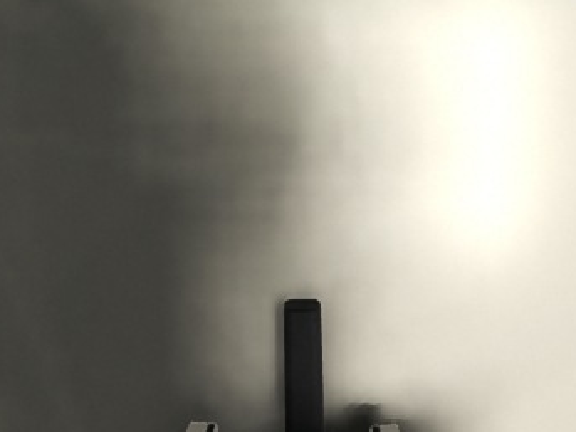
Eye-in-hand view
how far is it the surface at column 365, row 212 to the surface at column 205, row 340
(A) 2.1 inches
(B) 0.5 inches
(C) 1.1 inches
A
Is it more than 3 inches from the camera to the surface at column 311, row 422?
(A) No
(B) Yes
B
What's the camera's distance to the surface at column 365, row 212?
(A) 17.1 inches
(B) 5.0 inches
(C) 9.3 inches
(D) 31.7 inches
B
What's the z-distance of the surface at column 126, row 113 from the camera?
(A) 10.6 inches
(B) 4.9 inches
(C) 1.1 inches
(D) 2.3 inches
B
How much distance lies between the surface at column 217, row 162 and the surface at column 541, row 291, point to point?
(A) 3.7 inches
(B) 2.1 inches
A
